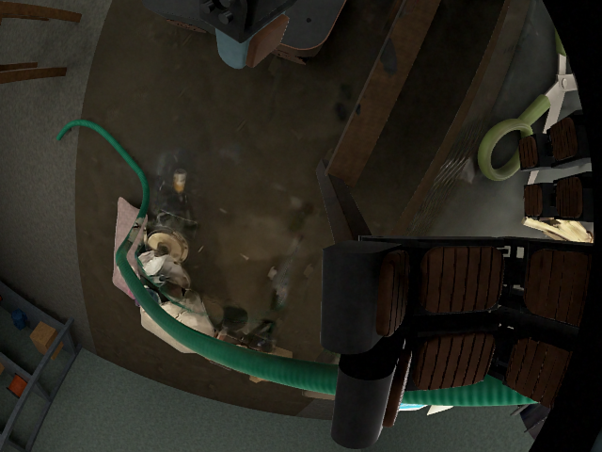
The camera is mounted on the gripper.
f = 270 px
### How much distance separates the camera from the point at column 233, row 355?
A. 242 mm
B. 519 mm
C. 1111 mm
A

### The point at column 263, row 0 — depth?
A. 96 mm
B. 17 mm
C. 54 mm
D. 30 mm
C

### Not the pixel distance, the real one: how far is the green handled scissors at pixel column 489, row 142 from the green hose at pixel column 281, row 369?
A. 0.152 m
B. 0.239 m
B

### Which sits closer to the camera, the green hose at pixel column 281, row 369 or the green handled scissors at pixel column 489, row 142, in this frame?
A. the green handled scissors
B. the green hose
A

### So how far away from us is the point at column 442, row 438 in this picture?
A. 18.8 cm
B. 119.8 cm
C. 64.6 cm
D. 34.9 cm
B

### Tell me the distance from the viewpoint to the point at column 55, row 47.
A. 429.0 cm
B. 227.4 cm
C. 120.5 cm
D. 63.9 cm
D

